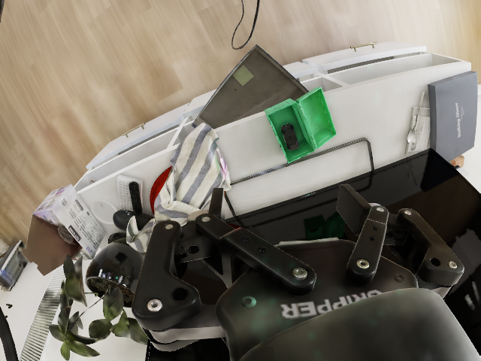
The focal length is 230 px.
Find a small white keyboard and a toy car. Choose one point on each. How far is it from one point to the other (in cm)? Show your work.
Small white keyboard: pixel (124, 187), depth ≈ 63.4 cm
Toy car: pixel (286, 128), depth ≈ 55.1 cm
Offset in the image plane ≈ 50.0 cm
Depth offset = 63.4 - 55.1 = 8.3 cm
Distance = √(offset in the image plane² + depth offset²) = √(50.0² + 8.3²) = 50.7 cm
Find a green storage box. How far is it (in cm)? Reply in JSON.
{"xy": [315, 123], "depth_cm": 55.6}
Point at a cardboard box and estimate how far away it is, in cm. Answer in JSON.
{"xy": [69, 222], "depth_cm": 59.8}
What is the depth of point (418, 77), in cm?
47.3
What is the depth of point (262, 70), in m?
0.673
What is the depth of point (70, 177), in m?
1.328
